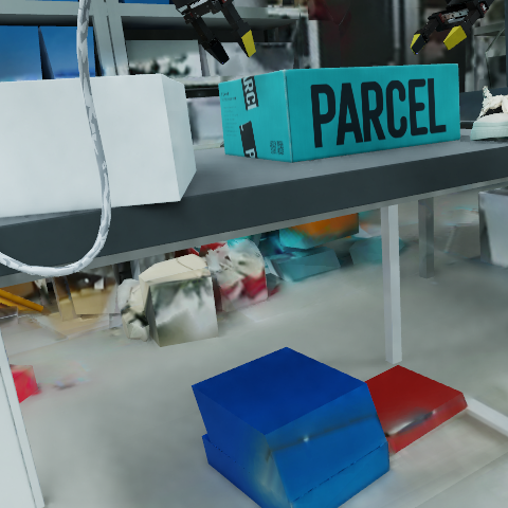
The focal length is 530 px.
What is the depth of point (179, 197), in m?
0.613
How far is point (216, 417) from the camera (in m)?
1.257
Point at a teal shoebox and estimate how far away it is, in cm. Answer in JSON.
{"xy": [308, 97], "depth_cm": 90.4}
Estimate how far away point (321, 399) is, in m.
1.222
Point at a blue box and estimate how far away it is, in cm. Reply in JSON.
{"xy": [318, 459], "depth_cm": 115.4}
